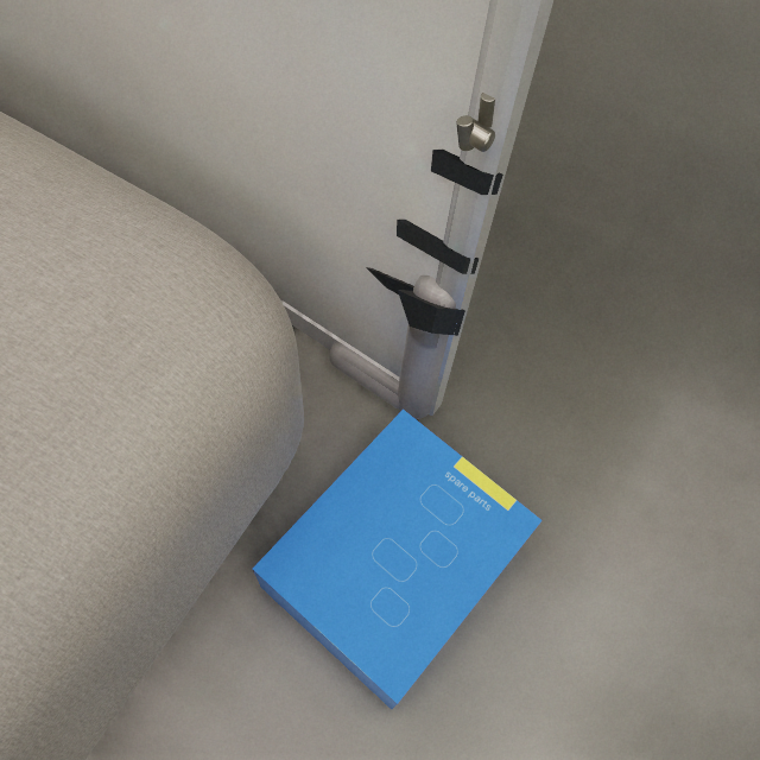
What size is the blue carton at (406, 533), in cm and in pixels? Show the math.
Physical size ≈ 21.5 cm
Edges: (320, 642), (466, 459)
Size in pixels = √((466 − 320)² + (642 − 459)²) = 234 px
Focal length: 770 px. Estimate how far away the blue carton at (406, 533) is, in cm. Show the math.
Distance from the camera = focal length × physical size / size in pixels = 770 × 21.5 / 234 = 70.7 cm
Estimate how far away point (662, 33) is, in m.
1.15
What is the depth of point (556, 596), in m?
0.77
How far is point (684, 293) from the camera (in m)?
0.94
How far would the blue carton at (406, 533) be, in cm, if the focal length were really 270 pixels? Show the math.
Distance from the camera = focal length × physical size / size in pixels = 270 × 21.5 / 234 = 24.8 cm
